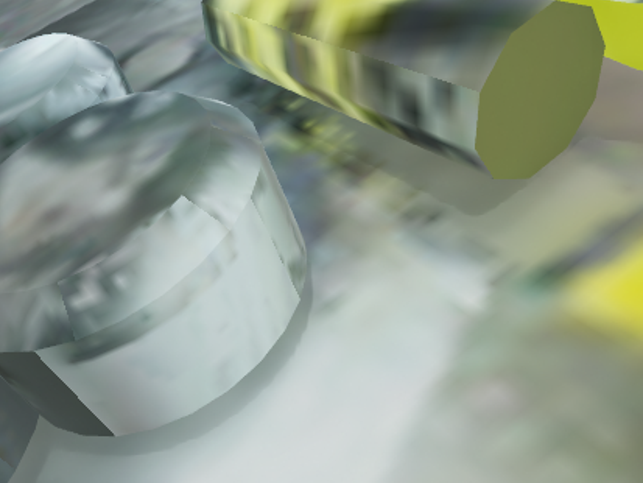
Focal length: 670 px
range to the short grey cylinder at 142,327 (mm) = 77
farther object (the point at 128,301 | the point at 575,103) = point at 575,103
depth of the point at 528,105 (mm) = 100
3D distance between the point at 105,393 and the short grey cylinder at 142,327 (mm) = 12
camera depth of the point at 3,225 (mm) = 88
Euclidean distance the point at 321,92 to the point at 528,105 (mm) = 39
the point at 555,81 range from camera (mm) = 102
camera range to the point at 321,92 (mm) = 126
